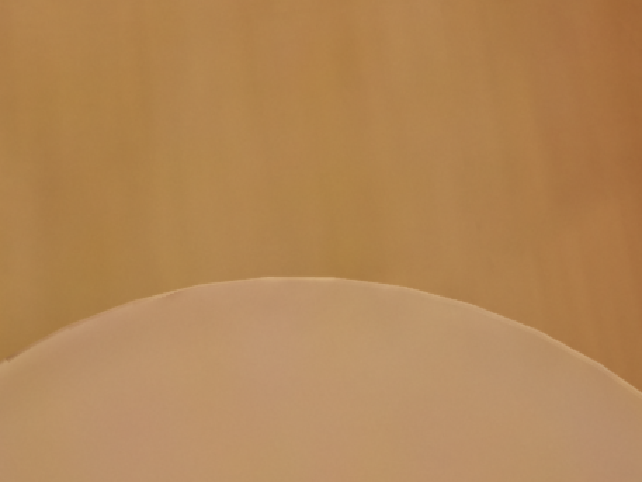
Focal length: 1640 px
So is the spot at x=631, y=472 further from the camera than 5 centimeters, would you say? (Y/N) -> Y
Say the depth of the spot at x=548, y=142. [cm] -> 22.9 centimeters
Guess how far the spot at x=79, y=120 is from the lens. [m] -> 0.228 meters
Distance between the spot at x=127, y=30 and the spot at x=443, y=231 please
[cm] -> 5.4 centimeters
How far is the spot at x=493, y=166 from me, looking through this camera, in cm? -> 22.8 centimeters
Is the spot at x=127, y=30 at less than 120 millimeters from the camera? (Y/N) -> N
